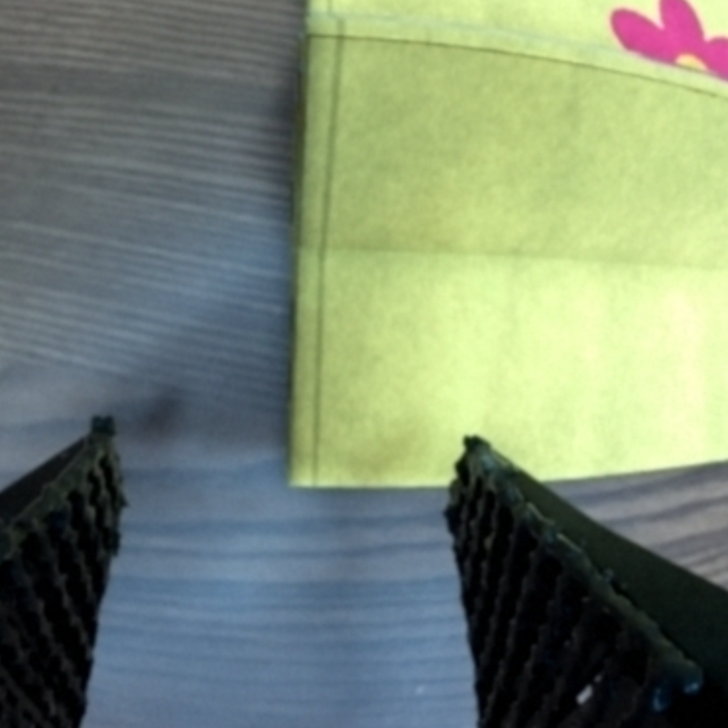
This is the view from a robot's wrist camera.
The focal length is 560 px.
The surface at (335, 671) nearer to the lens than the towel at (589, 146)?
no
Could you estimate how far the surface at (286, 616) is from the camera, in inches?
6.0 in
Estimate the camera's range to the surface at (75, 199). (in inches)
5.5 in
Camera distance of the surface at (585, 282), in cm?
15.1 cm
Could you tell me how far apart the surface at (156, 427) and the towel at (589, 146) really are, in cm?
13.2 cm
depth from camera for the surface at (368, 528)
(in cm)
15.4 cm
